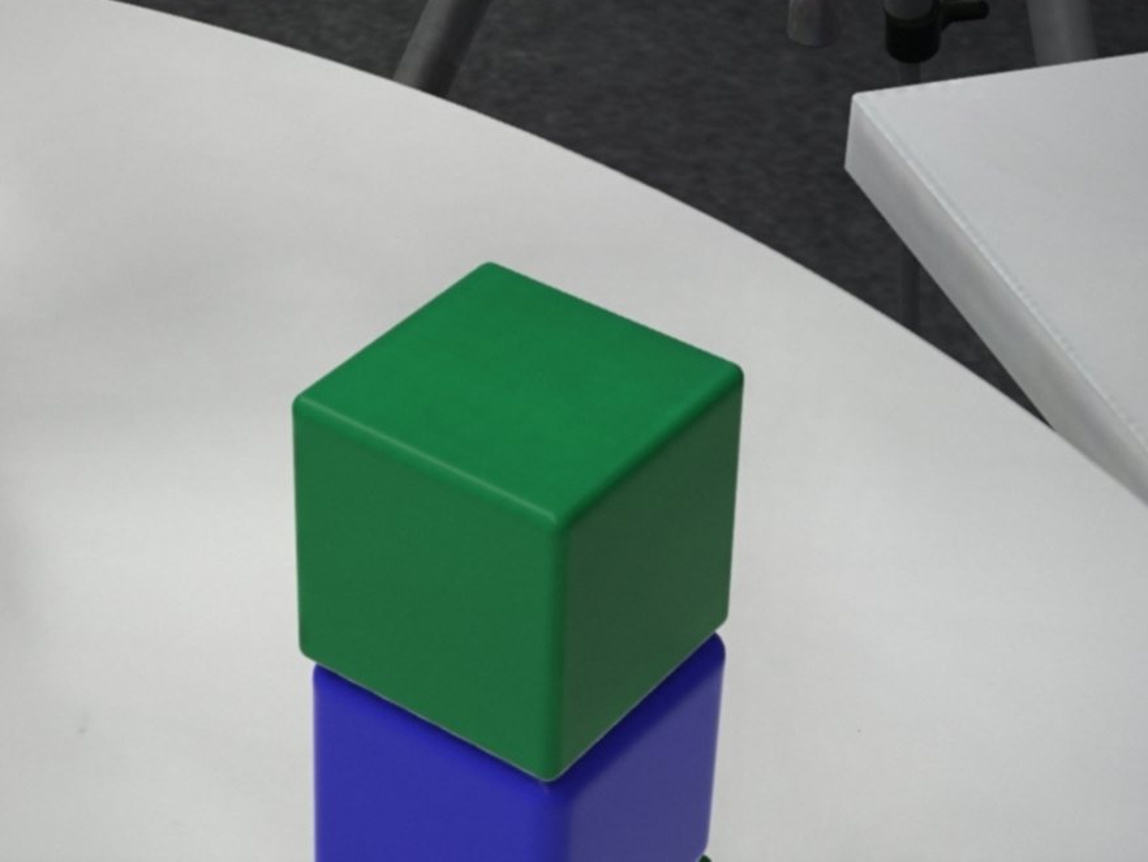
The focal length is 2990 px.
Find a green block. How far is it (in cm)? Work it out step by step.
Location: (560, 504)
Endpoints: (423, 718), (595, 305)
Apparent size = √((595 - 423)² + (718 - 305)²) = 447 px
Real size ≈ 6.8 cm
Depth = focal length · real size / apparent size = 2990 · 6.8 / 447 = 45.5 cm
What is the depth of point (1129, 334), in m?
0.826
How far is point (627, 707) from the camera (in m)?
0.456
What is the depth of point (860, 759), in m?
0.674
